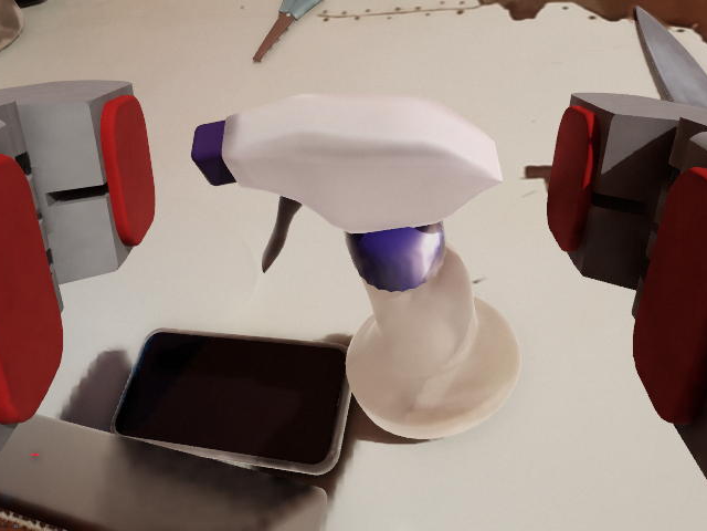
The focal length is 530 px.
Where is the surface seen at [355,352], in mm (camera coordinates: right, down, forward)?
(1, 43, 265)

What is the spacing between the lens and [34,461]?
22.8 centimetres

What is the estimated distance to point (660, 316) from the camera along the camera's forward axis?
2.76 inches

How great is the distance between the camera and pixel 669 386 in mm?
65

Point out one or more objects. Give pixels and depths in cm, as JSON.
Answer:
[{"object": "beige long-necked container", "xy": [399, 381], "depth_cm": 24.3}]

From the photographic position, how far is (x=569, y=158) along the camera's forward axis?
0.391 feet

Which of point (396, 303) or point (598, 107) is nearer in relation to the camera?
point (598, 107)

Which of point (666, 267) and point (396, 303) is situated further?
point (396, 303)

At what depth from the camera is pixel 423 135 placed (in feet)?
0.431

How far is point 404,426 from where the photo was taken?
25.9 centimetres

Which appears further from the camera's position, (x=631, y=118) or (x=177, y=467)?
(x=177, y=467)

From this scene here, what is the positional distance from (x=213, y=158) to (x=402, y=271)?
0.066 metres

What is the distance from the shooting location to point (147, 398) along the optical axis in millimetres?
345

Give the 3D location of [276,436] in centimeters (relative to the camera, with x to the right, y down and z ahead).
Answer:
(-4.5, 10.0, 31.2)

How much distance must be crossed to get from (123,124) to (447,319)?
0.425ft

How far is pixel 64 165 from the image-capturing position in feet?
0.329

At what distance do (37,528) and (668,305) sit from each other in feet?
0.600

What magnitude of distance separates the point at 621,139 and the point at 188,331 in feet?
1.042
